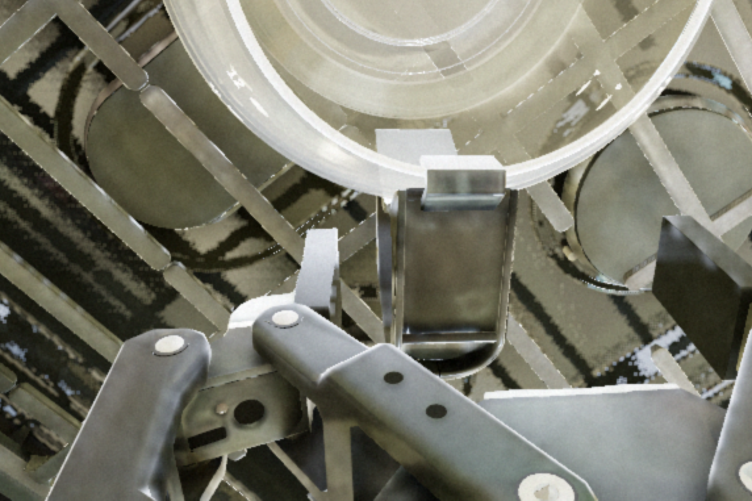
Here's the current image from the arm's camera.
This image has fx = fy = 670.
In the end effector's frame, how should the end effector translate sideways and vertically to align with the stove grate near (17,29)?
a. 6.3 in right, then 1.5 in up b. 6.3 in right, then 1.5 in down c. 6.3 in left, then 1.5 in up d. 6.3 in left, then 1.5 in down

c

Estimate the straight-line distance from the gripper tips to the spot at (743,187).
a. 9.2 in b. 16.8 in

a

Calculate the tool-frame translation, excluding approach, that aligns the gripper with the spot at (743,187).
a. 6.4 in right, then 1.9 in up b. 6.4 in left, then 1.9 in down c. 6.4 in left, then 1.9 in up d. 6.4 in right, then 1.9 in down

d

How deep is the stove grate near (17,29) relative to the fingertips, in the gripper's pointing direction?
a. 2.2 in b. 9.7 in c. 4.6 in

c

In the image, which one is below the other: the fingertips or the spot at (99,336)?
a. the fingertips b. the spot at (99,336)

b

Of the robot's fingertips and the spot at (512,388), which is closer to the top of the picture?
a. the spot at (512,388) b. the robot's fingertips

b

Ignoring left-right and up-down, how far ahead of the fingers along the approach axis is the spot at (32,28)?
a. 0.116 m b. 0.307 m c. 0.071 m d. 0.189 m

a

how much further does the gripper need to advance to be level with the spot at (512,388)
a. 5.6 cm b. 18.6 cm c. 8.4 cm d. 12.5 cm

b

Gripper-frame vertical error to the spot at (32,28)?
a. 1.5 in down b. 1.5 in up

b

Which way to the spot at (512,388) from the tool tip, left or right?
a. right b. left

a

